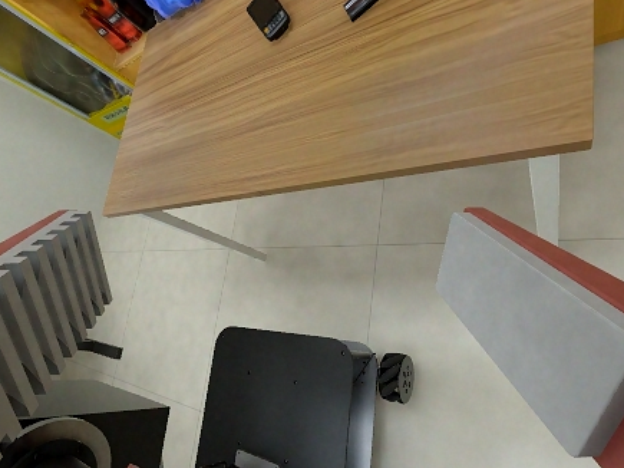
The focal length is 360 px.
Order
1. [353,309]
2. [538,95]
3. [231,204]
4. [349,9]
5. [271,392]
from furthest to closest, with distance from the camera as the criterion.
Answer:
[231,204]
[353,309]
[271,392]
[349,9]
[538,95]

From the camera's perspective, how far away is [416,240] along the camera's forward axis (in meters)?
1.324

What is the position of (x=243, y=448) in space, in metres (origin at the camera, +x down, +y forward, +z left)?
(0.679, 1.062, 0.222)

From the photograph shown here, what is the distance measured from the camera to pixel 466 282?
0.226 ft

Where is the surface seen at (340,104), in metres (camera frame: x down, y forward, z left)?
(-0.237, 0.701, -0.048)

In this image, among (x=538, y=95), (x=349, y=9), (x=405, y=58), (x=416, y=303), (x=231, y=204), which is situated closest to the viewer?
(x=538, y=95)

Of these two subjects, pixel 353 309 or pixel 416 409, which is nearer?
pixel 416 409

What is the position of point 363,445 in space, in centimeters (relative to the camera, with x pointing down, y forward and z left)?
(64.4, 104.9, -15.0)

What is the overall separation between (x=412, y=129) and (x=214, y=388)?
1052 mm

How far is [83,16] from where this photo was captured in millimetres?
1386

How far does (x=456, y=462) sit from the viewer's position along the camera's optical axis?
3.413 ft

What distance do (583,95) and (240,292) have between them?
4.797 feet

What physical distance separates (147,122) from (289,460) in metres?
1.097

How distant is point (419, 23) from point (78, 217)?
72.6 centimetres

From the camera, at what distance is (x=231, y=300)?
1.709 meters

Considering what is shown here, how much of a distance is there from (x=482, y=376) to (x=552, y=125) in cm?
83.9

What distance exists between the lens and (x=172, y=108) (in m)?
1.047

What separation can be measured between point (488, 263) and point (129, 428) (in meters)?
0.677

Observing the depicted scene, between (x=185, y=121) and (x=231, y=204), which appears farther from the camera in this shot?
(x=231, y=204)

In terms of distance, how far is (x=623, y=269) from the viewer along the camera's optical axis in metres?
1.009

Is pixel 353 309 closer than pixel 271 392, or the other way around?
pixel 271 392

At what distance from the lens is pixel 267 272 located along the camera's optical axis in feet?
5.396

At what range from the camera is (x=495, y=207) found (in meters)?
1.224
